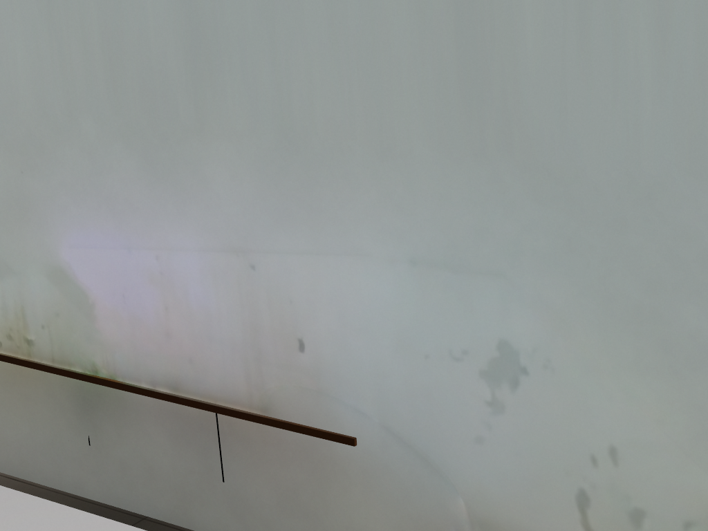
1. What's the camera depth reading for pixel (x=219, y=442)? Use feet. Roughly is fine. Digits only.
11
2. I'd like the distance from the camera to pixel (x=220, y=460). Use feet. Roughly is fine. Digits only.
11
